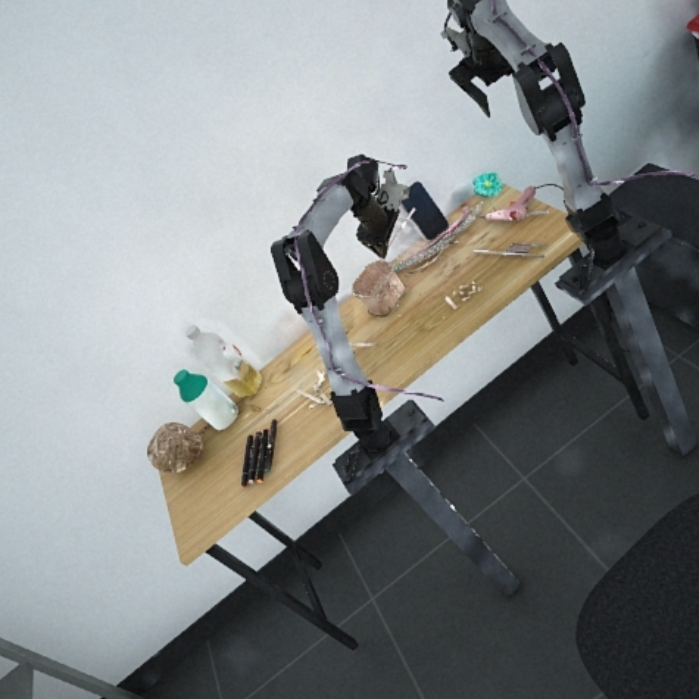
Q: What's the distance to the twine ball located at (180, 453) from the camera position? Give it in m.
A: 1.64 metres
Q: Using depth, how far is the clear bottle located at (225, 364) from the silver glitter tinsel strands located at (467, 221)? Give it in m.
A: 0.72 metres
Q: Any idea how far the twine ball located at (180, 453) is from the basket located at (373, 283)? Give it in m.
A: 0.65 metres
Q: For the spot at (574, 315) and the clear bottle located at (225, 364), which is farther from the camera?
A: The spot at (574, 315)
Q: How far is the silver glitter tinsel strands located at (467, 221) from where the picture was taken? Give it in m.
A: 1.72 metres
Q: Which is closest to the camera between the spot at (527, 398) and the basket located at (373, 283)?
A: The basket located at (373, 283)
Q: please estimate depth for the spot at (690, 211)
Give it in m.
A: 1.77 metres
